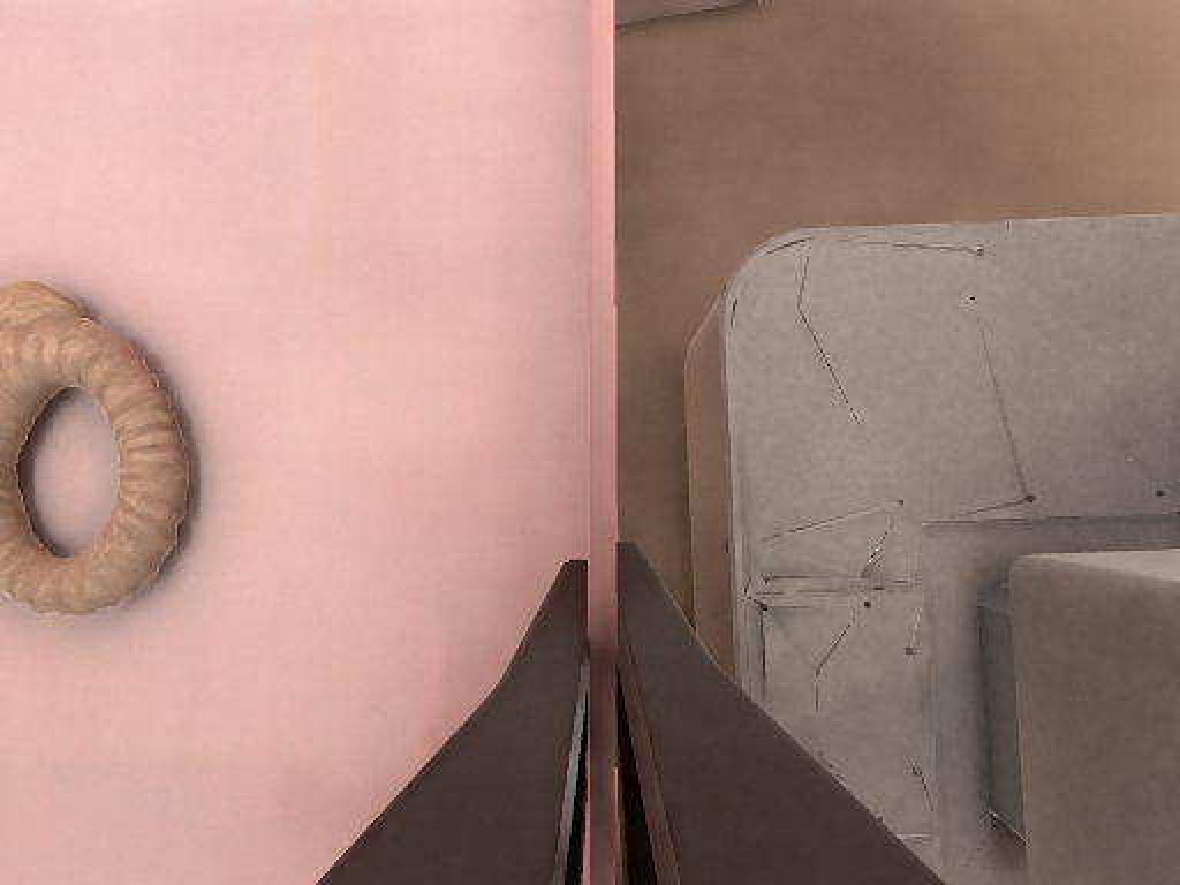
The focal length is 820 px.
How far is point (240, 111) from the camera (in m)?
0.216
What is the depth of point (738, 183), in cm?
69.0
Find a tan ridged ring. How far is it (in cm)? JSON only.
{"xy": [79, 353], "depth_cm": 19.3}
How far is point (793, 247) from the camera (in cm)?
42.9
